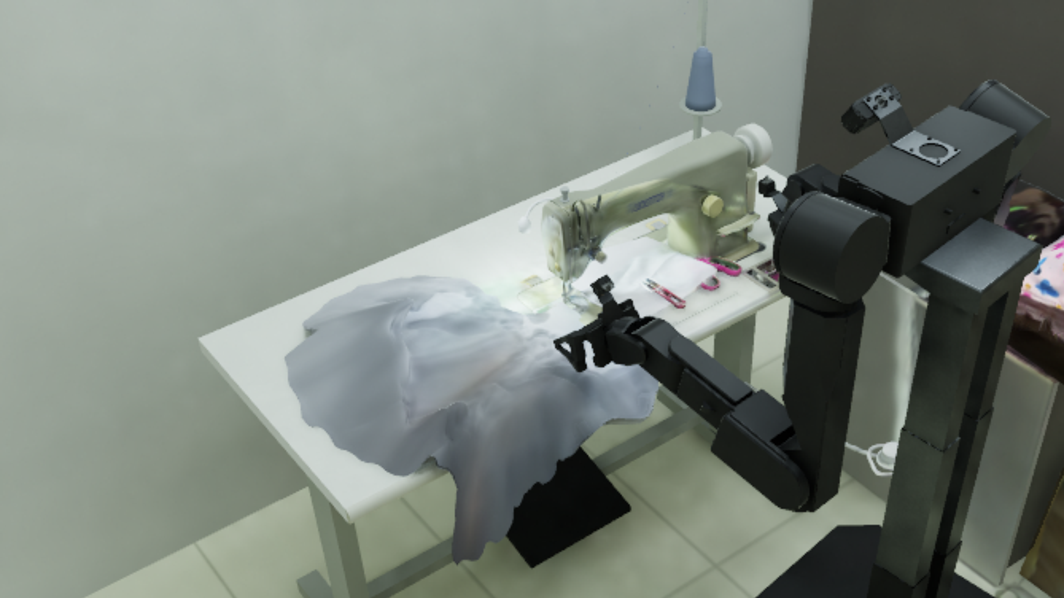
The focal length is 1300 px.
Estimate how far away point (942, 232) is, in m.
1.78
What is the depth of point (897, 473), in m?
2.03
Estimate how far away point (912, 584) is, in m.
2.13
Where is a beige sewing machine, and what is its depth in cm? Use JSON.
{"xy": [608, 213], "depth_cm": 232.4}
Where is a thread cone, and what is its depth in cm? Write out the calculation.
Pixel: (703, 66)
Opposite edges: (700, 46), (700, 110)
Size in the image = 110 − 46 = 64 px
Physical size ≈ 13.2 cm
Depth = focal length × physical size ÷ size in the image = 1300 × 13.2 ÷ 64 = 268.1 cm
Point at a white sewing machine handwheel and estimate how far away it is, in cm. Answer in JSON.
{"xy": [757, 143], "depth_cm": 248.6}
